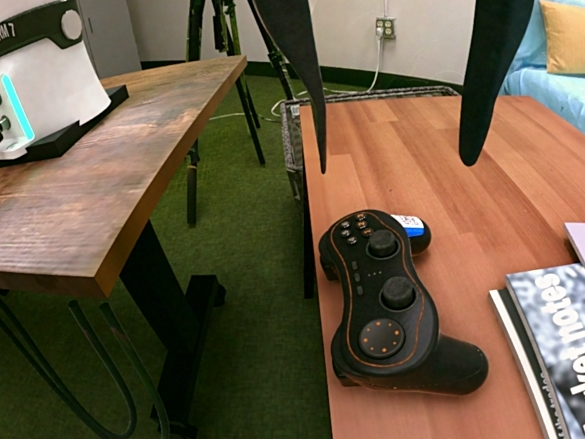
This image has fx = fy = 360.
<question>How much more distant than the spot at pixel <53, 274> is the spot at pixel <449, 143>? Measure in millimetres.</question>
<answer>251</answer>
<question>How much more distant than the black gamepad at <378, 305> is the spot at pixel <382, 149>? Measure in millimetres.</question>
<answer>228</answer>
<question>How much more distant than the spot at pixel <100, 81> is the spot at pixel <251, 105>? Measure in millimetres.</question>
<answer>970</answer>
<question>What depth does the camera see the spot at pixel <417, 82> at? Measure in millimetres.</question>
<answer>1755</answer>
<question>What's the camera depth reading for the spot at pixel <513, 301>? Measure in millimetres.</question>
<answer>219</answer>
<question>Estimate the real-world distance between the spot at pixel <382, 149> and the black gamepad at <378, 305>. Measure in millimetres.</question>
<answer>273</answer>
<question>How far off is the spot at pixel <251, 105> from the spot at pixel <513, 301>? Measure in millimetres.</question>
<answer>1477</answer>
